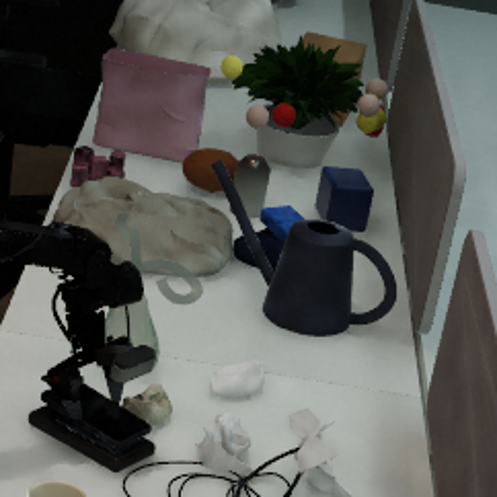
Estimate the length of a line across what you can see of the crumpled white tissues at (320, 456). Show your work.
Actual size ≈ 5.9 cm
Edge pixels: (297, 464), (336, 452)
Apparent size = √((336 − 297)² + (464 − 452)²) = 41 px
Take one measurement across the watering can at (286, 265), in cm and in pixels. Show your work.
Actual size ≈ 18.3 cm
Edge pixels: (263, 309), (311, 220)
Apparent size = √((311 − 263)² + (309 − 220)²) = 101 px
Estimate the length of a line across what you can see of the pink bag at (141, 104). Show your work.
Actual size ≈ 22.7 cm
Edge pixels: (100, 96), (202, 116)
Apparent size = √((202 − 100)² + (116 − 96)²) = 104 px
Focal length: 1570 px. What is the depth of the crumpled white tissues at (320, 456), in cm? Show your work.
Distance from the camera = focal length × actual size ÷ apparent size = 1570 × 5.9 ÷ 41 = 225.9 cm
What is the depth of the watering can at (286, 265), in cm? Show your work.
Distance from the camera = focal length × actual size ÷ apparent size = 1570 × 18.3 ÷ 101 = 284.5 cm
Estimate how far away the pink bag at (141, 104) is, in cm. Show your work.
Distance from the camera = focal length × actual size ÷ apparent size = 1570 × 22.7 ÷ 104 = 342.7 cm
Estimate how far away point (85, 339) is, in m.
2.28
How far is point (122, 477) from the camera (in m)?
2.28
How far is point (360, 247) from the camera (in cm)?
277.3
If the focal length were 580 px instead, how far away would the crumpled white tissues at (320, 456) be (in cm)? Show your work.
Distance from the camera = focal length × actual size ÷ apparent size = 580 × 5.9 ÷ 41 = 83.5 cm
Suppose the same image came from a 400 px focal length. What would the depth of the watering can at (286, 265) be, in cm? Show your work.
Distance from the camera = focal length × actual size ÷ apparent size = 400 × 18.3 ÷ 101 = 72.5 cm
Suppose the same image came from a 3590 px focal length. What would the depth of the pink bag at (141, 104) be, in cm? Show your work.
Distance from the camera = focal length × actual size ÷ apparent size = 3590 × 22.7 ÷ 104 = 783.6 cm
